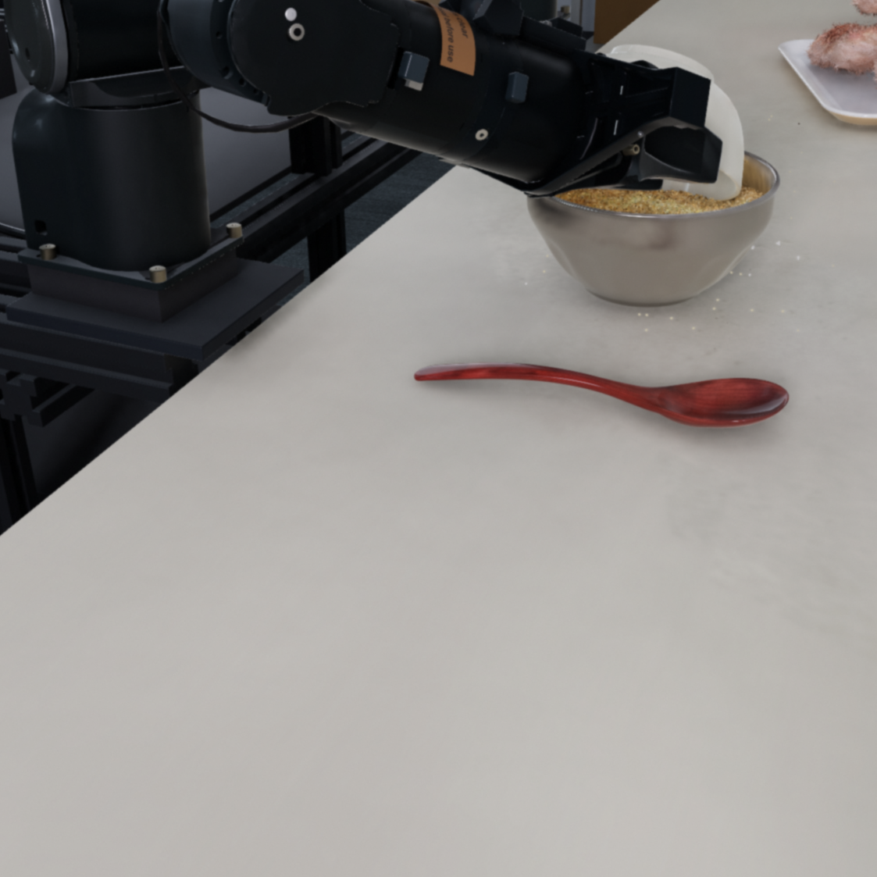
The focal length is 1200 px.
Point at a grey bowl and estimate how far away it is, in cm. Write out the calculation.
Location: (706, 252)
Endpoints: (556, 259), (772, 214)
Size in pixels = sqrt((772 - 556)**2 + (259 - 214)**2) = 221 px
Physical size ~ 11.6 cm
Distance = focal length * physical size / size in pixels = 1200 * 11.6 / 221 = 63.0 cm
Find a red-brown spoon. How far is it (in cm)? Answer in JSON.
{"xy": [764, 404], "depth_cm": 55.0}
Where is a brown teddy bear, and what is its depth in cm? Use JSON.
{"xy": [831, 51], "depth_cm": 105.9}
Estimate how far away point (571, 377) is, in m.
0.57
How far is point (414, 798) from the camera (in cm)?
37.1
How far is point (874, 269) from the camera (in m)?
0.71
